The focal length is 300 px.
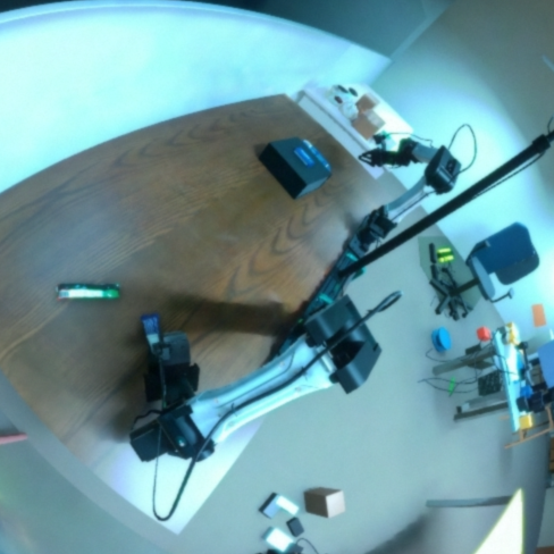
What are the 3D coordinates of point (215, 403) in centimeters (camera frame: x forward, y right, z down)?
(33.1, -7.3, 15.0)

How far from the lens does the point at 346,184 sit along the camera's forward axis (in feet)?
4.17

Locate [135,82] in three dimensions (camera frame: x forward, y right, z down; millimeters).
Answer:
(677, -404, -559)

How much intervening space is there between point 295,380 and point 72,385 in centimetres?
42.4

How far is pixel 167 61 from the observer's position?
700mm

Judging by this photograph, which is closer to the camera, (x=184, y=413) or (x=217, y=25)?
(x=184, y=413)

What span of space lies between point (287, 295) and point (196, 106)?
2.765 feet

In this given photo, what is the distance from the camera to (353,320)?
370 mm

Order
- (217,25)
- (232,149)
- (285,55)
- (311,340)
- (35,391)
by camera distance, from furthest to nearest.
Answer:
1. (285,55)
2. (232,149)
3. (217,25)
4. (35,391)
5. (311,340)

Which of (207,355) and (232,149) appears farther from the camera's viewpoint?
(232,149)

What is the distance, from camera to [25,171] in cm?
58.1

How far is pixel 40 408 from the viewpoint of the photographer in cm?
38.8

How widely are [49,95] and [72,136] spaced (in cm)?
18.4

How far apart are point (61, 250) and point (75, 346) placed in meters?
0.21

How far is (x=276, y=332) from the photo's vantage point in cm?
73.8

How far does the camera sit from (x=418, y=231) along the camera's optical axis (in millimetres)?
693

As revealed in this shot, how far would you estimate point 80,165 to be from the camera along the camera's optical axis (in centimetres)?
63.2
